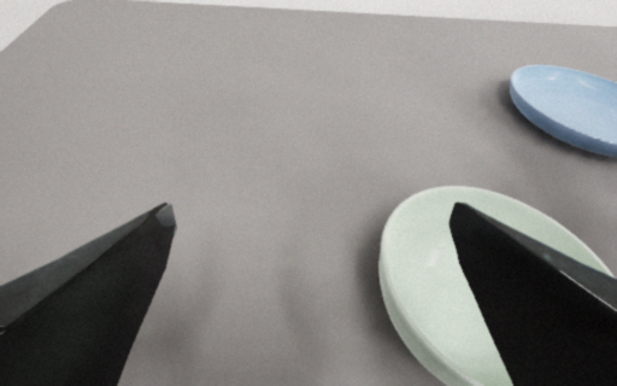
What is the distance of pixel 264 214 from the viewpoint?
0.267m

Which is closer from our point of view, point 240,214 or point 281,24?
point 240,214

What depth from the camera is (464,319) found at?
217 mm

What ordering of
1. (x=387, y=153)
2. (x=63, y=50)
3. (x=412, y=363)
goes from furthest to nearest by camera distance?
(x=63, y=50), (x=387, y=153), (x=412, y=363)

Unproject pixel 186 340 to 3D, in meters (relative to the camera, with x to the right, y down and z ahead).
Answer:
(-0.071, 0.086, 0.194)

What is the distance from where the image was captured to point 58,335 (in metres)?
0.065

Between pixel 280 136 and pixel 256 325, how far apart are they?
0.194 metres

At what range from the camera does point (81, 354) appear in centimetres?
7.0

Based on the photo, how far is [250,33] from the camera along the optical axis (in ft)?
1.705

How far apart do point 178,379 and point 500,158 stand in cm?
35.4

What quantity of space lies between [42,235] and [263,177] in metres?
0.164

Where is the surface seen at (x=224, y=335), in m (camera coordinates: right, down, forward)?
(-0.050, 0.085, 0.198)

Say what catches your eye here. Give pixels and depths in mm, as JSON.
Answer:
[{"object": "blue plate", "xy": [540, 92], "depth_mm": 469}]

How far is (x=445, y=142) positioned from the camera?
14.37 inches

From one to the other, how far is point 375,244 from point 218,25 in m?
0.449

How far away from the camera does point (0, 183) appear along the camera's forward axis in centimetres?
26.0

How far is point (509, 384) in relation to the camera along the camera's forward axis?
184 millimetres

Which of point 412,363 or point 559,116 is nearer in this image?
point 412,363
